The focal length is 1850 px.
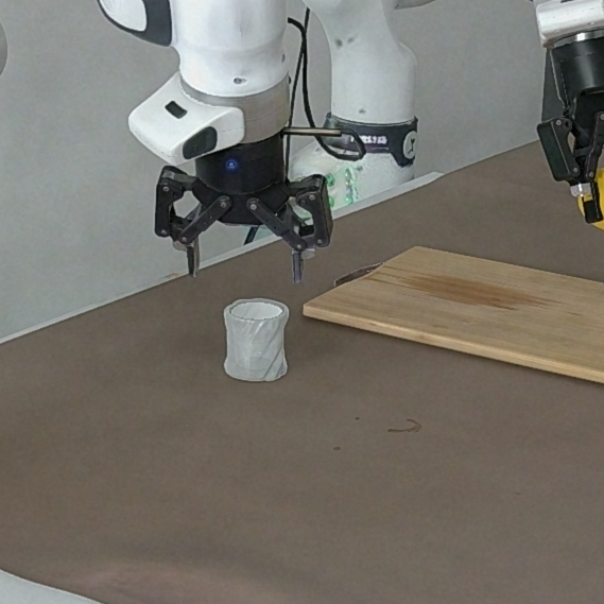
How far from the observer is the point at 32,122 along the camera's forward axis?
2.56 m

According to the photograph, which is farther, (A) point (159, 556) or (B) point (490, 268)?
(B) point (490, 268)

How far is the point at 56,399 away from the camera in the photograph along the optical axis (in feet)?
5.26

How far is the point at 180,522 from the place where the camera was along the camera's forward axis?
1.38 meters

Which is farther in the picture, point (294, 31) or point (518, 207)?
point (294, 31)

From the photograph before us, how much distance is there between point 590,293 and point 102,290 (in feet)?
3.52

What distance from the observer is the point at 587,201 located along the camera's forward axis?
1761 millimetres

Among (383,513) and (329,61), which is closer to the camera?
(383,513)

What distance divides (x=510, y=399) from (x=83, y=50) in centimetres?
119.1

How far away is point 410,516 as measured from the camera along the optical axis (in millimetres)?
1397

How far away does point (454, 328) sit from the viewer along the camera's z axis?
69.21 inches

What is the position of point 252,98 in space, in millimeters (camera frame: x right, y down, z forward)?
(-39, -160, 1453)

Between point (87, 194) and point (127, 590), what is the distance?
1474mm

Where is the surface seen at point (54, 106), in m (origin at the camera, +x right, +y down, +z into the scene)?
(-0.346, -0.274, 2.594)

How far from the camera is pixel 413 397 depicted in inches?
64.03

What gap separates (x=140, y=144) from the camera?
9.069 feet

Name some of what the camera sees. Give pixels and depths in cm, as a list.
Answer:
- wooden cutting board [545, 314]: 180.2 cm
- whitish grey cup [247, 325]: 163.8 cm

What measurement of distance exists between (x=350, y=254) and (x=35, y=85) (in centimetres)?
72.7
